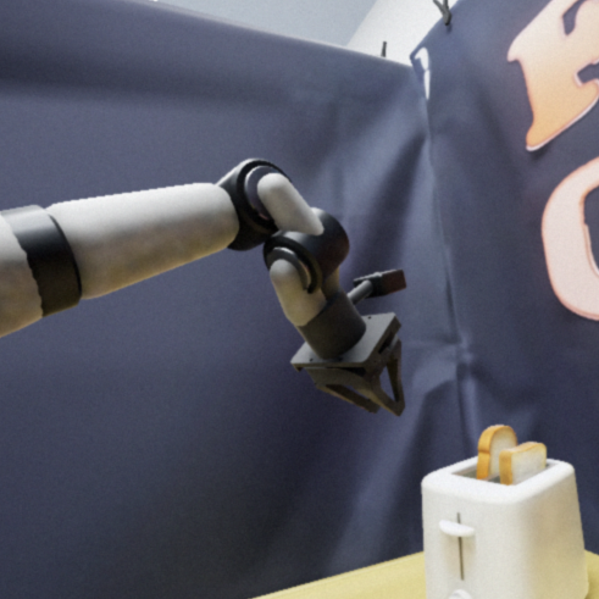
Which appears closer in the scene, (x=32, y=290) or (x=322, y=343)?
(x=32, y=290)

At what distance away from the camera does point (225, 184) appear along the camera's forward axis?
0.33m

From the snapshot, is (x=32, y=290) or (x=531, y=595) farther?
(x=531, y=595)

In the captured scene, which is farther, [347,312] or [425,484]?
[425,484]

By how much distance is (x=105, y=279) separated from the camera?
0.27 meters

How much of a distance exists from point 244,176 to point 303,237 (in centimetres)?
6.5

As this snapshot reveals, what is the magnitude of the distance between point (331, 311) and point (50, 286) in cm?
21.0

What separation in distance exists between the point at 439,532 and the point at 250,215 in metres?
0.41

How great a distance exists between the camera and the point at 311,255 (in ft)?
1.06

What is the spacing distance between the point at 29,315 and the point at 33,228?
47 mm

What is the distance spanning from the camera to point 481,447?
550 millimetres

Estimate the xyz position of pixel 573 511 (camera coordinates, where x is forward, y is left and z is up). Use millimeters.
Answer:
(518, -340, -262)

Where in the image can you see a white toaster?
(486, 526)

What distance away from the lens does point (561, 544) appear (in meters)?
0.48

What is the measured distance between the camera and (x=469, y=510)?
0.46 m

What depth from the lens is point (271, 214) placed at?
1.084ft

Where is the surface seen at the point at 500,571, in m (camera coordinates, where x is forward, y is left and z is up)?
(0.431, -0.205, -0.275)

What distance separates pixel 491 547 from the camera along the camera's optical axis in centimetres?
43.8
